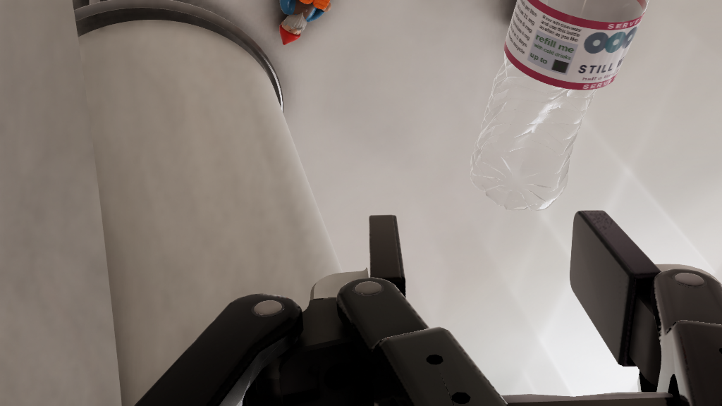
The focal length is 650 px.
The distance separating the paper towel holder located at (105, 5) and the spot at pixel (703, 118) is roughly 16.6 inches.
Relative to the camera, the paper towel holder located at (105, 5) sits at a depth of 11.4 inches.
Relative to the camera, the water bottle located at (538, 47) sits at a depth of 13.1 inches.
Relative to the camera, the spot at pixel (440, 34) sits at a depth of 14.5 inches.
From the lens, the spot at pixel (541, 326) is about 25.3 inches away.
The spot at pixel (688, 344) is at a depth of 3.7 inches.
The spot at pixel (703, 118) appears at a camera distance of 19.2 inches.
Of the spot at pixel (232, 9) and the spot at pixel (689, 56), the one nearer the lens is the spot at pixel (232, 9).
